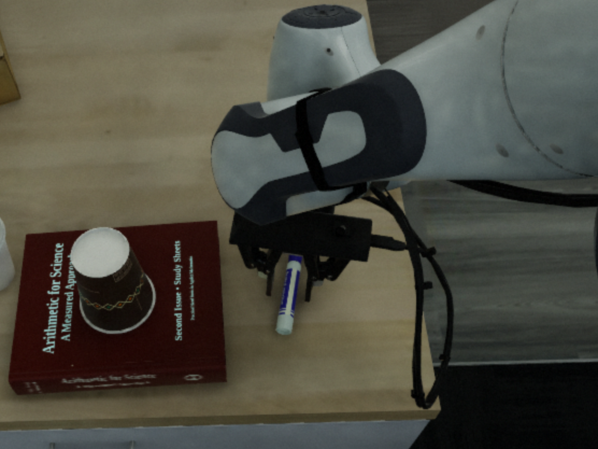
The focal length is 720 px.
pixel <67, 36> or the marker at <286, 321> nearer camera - The marker at <286, 321>.
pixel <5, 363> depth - 31.8 inches.
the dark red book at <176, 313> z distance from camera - 31.9 inches.
